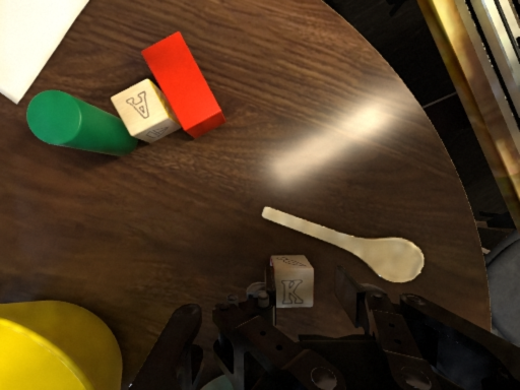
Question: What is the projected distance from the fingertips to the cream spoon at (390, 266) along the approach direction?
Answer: 2.4 cm

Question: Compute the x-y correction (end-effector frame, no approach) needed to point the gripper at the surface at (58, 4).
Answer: left 18.6 cm and up 20.9 cm

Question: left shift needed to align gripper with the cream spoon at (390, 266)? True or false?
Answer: false

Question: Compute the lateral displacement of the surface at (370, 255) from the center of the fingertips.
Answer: right 6.3 cm

